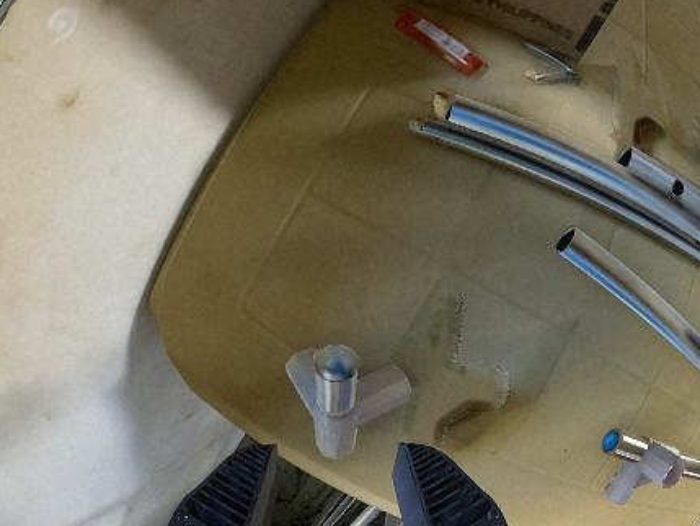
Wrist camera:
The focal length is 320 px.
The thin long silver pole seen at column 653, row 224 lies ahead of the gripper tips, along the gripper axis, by 73 millimetres.
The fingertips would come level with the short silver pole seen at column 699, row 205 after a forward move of 56 millimetres.
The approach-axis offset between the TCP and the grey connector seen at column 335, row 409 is 43 millimetres.
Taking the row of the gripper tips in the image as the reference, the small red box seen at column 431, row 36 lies above it.
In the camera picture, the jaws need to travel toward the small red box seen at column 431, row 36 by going up.
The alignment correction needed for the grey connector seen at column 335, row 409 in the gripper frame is 1 millimetre to the left and 15 millimetres down.
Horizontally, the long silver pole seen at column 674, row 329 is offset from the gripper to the right.
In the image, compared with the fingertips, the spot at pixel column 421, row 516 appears lower.
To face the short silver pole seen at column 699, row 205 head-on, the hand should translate 289 millimetres to the right and 97 millimetres up.
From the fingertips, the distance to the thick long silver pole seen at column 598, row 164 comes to 231 millimetres.
